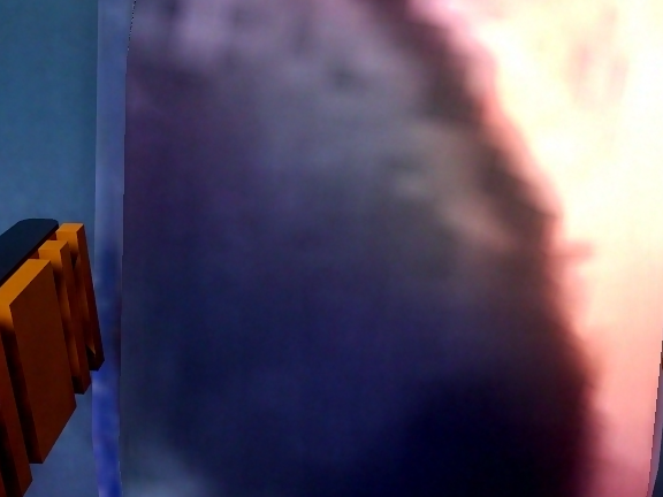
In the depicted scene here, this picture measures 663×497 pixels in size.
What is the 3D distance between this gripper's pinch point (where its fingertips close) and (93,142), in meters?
0.06

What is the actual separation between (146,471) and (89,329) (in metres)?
0.02

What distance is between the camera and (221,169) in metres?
0.06

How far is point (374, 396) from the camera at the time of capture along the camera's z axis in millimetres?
61

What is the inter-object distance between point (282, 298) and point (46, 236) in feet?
0.08

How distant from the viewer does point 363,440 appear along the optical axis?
2.42 inches

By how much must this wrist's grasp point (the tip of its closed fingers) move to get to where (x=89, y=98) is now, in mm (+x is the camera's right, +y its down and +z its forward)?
(-42, -28, 35)

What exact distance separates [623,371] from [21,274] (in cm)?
5.2

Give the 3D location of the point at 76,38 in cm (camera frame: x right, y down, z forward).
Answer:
(-3.8, -3.1, 10.8)

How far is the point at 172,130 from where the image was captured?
0.200 feet

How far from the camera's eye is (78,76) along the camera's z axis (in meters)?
0.11

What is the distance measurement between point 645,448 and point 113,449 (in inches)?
2.11

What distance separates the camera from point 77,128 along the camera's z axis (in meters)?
0.11

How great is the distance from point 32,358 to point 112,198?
0.02 meters

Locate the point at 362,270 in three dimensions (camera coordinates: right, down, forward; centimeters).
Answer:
(0.3, 0.2, 6.0)

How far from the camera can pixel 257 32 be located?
5.9 cm

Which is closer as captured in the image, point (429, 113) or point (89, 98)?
point (429, 113)

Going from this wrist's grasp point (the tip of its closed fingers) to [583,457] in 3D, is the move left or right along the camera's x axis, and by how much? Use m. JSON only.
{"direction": "right", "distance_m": 0.017}

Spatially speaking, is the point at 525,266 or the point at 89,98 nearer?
the point at 525,266

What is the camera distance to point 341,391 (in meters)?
0.06

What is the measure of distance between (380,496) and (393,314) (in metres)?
0.02

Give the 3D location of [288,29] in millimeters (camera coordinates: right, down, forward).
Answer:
(-4, -18, 59)

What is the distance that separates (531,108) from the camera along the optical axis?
2.31 inches
